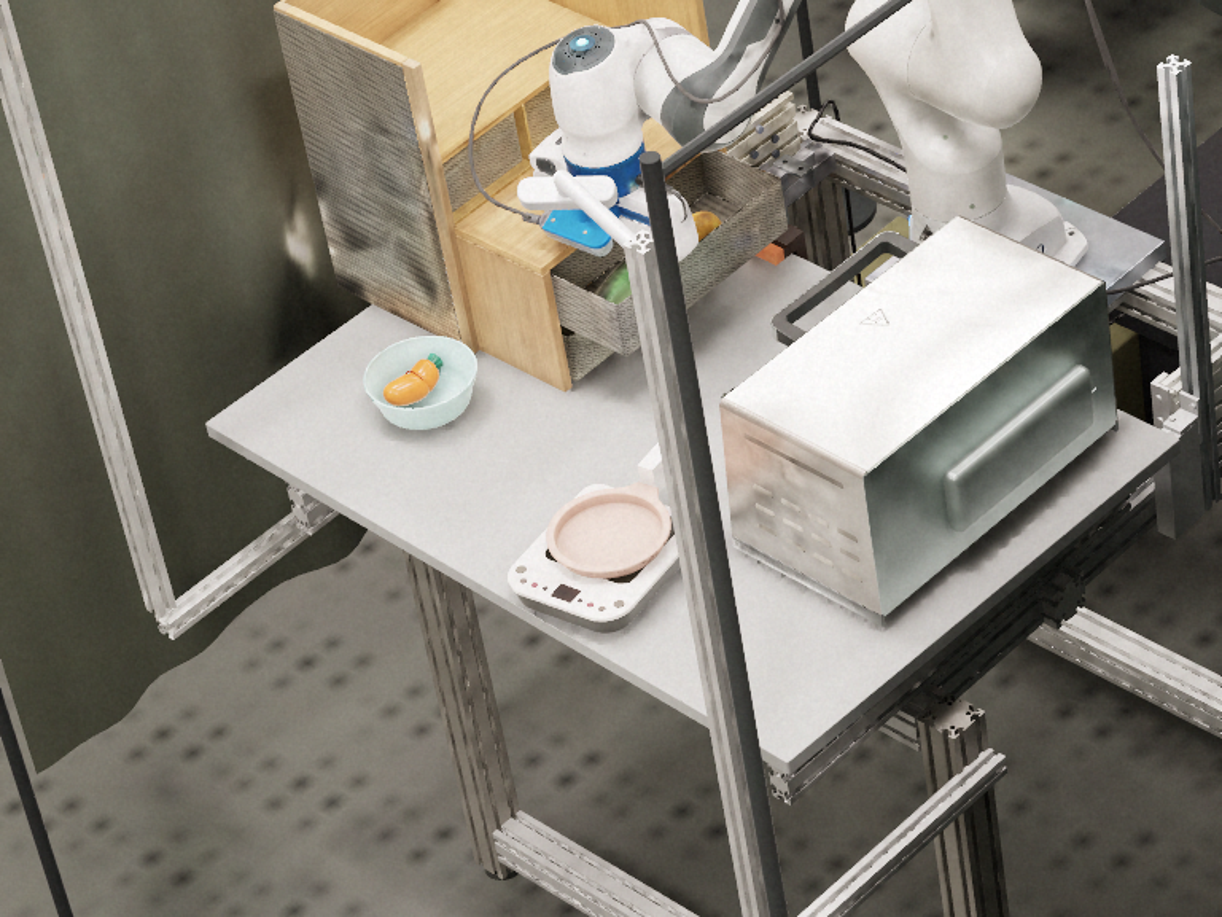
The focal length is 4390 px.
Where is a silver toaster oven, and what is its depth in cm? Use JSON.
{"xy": [899, 464], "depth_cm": 444.0}
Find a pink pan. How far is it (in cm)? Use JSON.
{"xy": [599, 526], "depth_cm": 467.2}
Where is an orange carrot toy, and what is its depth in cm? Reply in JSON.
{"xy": [420, 379], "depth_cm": 491.0}
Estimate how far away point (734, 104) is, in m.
4.616
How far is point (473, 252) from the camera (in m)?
4.876
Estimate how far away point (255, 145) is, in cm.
505.2
